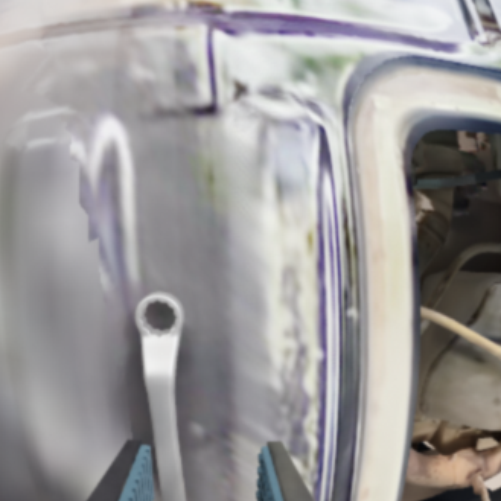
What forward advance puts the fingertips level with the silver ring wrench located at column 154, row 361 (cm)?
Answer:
It's 2.9 centimetres.
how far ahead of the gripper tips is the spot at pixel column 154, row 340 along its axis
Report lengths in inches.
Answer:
1.3 inches.
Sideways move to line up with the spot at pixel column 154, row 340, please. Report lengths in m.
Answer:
That's 0.020 metres left.
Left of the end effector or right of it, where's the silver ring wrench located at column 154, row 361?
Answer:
Should be left.
